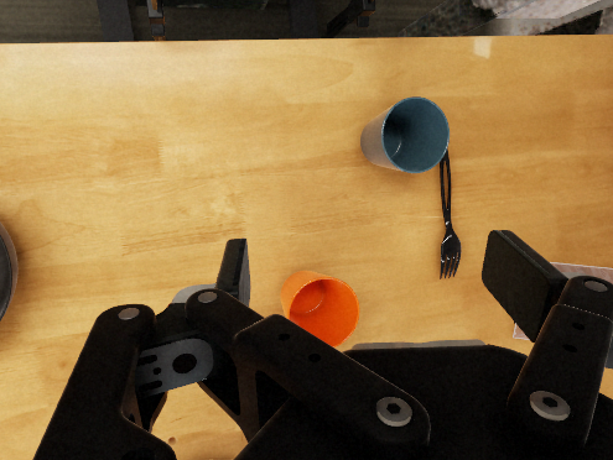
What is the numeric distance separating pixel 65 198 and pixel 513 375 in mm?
462

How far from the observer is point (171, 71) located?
1.498 ft

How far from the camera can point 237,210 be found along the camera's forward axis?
0.492m

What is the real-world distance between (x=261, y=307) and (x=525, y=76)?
44.4 centimetres

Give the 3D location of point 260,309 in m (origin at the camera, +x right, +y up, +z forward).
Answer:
(-0.054, -0.094, 0.513)

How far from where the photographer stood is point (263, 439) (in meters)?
0.075

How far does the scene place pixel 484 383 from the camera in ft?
0.286

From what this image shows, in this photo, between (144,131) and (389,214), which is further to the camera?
(389,214)

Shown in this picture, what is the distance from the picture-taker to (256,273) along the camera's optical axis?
1.663 ft

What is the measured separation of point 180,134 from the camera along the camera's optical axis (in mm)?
466

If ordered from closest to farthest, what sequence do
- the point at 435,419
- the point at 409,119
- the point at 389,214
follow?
the point at 435,419 < the point at 409,119 < the point at 389,214

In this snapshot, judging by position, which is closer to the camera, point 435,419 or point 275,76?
point 435,419

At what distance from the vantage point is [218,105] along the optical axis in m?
0.474

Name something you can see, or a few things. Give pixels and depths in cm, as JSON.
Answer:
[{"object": "dark blue cup", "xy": [421, 134], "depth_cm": 49.7}, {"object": "black fork", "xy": [453, 246], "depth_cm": 55.3}]

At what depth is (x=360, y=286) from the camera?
1.785 ft

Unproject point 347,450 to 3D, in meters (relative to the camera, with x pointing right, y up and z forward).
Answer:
(0.007, -0.036, 0.073)

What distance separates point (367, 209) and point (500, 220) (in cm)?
18.9

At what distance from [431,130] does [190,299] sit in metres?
0.424
